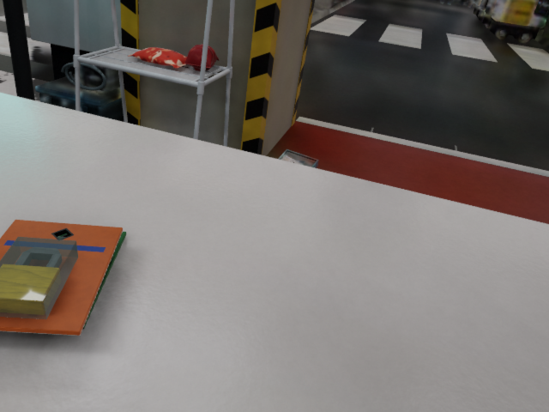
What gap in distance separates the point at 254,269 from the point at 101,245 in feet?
0.261

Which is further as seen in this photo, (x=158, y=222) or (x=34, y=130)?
(x=34, y=130)

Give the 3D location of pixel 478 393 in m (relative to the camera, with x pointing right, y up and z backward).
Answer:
(0.086, -0.079, -0.193)

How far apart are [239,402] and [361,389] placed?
5.1 cm

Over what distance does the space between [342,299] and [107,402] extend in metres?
0.121

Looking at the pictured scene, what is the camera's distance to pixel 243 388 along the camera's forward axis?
0.179 meters

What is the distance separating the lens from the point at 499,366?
20.8 centimetres

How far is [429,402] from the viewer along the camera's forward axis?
0.609ft

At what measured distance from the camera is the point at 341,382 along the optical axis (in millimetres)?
188

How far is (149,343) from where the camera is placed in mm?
191

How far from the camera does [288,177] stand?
0.344m

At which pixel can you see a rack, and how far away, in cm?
(134, 67), 172.2 cm

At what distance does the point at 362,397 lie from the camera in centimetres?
18.3

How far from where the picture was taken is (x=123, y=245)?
0.806 ft

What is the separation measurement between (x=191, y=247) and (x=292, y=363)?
0.302 feet

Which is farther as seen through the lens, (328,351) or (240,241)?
(240,241)

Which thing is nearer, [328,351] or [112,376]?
[112,376]

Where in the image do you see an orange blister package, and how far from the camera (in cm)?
(31,257), 18.8 cm

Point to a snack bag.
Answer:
(173, 57)

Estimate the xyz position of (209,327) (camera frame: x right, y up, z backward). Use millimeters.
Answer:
(-29, -55, -204)
